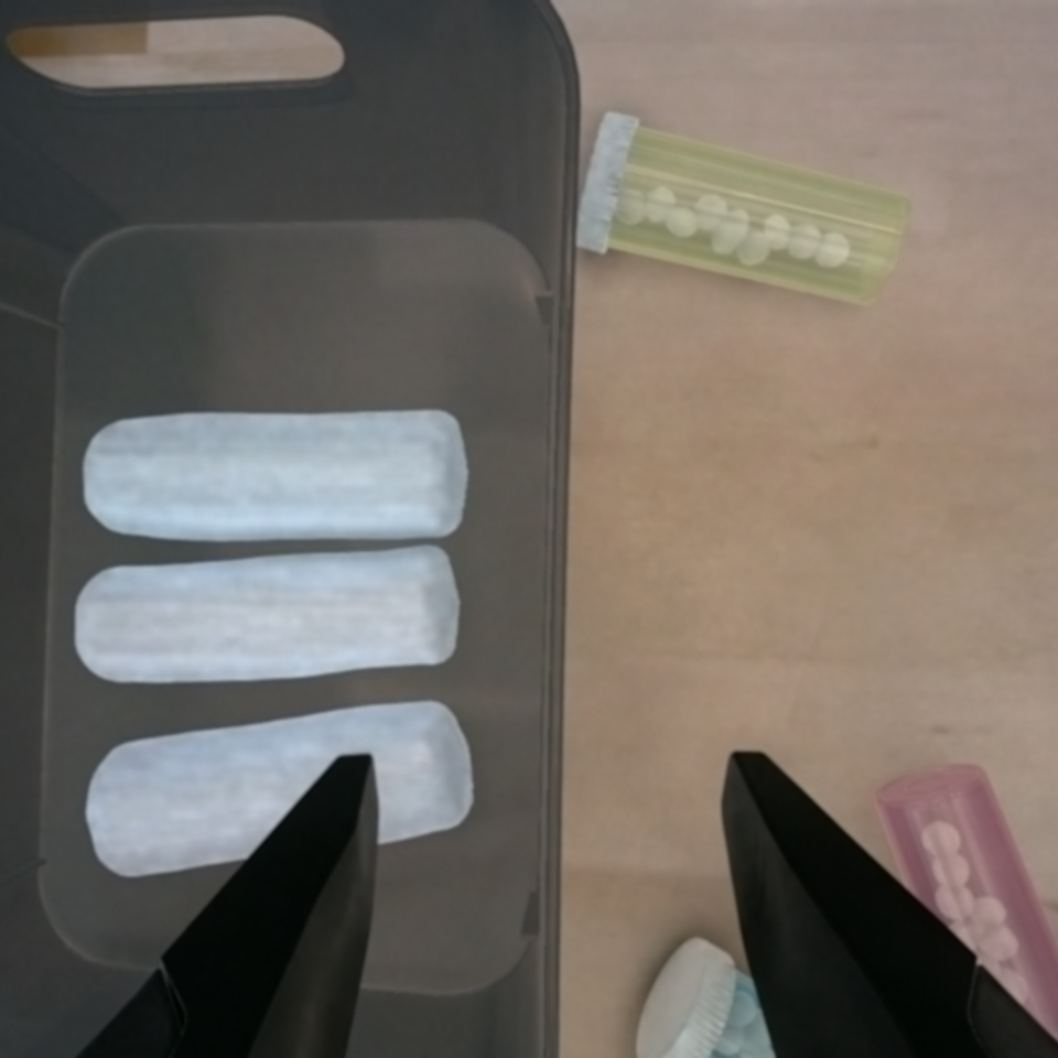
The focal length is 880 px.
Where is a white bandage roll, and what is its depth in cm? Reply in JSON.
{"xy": [260, 489], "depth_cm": 17.8}
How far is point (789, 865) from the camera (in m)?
0.083
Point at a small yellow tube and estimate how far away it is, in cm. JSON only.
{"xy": [737, 208], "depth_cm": 17.2}
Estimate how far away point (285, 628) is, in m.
0.175
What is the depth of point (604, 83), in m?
0.200
